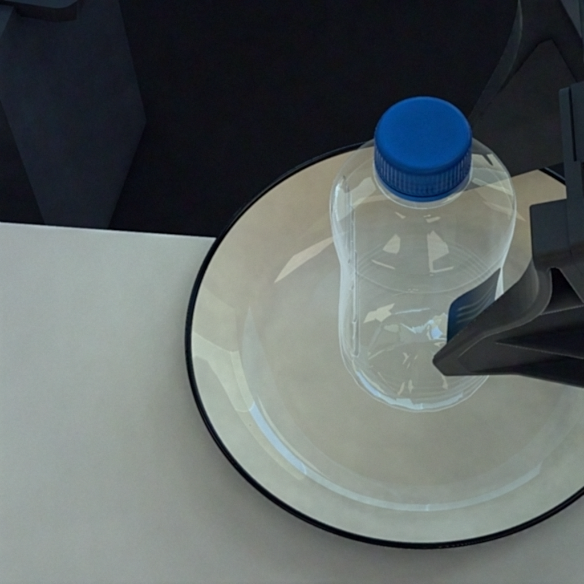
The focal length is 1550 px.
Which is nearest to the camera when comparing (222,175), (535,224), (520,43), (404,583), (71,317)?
(535,224)

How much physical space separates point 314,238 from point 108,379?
104 mm

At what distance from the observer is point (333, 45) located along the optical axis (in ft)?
3.234

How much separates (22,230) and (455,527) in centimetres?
23.7

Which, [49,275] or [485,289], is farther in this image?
[49,275]

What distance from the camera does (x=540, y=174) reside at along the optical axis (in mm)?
638

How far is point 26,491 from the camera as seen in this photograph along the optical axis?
0.615 meters

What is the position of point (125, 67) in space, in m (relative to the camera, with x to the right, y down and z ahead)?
(-0.097, -0.131, 0.903)

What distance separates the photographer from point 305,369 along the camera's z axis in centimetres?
62.5

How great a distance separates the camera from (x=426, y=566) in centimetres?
58.9

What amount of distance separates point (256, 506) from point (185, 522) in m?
0.028

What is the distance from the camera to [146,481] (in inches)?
24.17

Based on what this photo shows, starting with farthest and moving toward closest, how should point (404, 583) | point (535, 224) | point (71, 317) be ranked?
1. point (71, 317)
2. point (404, 583)
3. point (535, 224)

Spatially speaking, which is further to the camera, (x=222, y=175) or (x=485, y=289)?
(x=222, y=175)

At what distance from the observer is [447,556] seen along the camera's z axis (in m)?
0.590

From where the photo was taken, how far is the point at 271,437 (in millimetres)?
606

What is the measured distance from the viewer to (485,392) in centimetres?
61.5

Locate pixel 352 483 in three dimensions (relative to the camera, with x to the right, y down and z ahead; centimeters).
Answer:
(2.3, 7.4, 59.7)

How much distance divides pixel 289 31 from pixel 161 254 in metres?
0.362

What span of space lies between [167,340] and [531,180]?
0.164 meters

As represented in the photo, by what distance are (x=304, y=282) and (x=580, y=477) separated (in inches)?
5.67

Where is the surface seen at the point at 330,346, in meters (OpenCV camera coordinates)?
(0.016, 0.022, 0.629)

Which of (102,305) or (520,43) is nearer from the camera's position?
(520,43)
